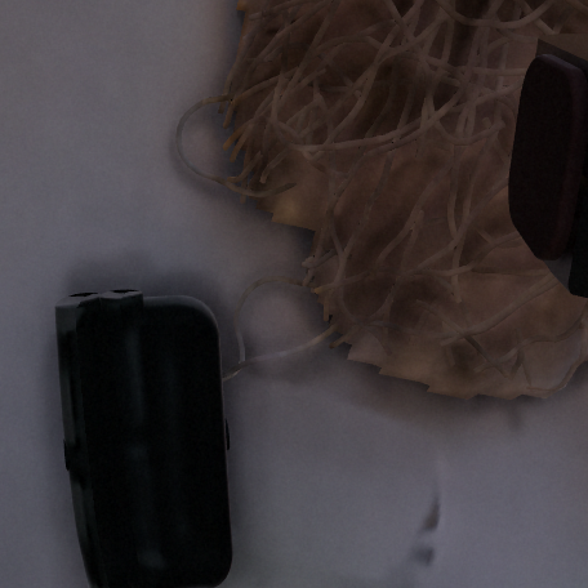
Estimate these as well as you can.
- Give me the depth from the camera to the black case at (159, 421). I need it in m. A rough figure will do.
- ~0.26 m
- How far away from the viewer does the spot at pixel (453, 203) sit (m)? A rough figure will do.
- ~0.23 m
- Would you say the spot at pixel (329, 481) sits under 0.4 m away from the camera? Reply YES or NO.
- YES
